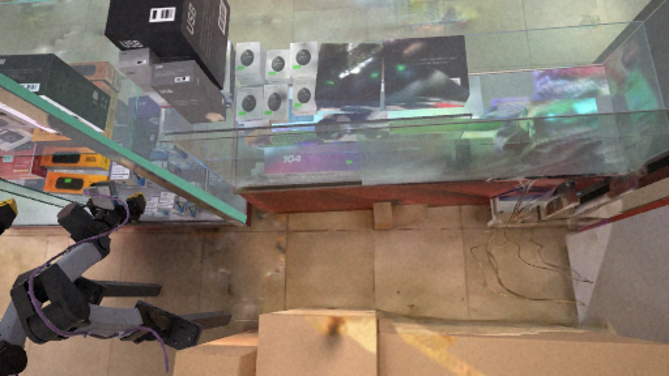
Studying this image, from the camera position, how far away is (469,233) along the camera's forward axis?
1.622m

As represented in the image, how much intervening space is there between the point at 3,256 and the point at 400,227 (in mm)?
1713

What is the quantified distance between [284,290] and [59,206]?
82.9cm

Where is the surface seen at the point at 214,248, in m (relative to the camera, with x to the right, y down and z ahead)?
(-0.495, 0.252, 1.703)

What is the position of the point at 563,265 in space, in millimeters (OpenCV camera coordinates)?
(869, 295, 1558)

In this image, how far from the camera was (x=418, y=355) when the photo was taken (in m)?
0.936

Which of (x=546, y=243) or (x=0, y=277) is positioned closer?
(x=546, y=243)

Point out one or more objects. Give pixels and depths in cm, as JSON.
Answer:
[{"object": "dark grey box", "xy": [184, 84], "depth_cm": 74.2}]

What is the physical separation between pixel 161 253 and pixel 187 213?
0.940 ft

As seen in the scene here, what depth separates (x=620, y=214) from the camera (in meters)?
1.229

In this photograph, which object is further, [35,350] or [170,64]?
[35,350]

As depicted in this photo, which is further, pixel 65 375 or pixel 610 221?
pixel 65 375

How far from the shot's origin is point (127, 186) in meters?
1.261

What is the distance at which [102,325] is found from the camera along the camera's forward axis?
882mm

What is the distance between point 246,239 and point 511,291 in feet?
3.475

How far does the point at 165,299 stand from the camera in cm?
167.0

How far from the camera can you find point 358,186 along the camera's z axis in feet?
4.330

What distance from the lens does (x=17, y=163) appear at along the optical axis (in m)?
1.276
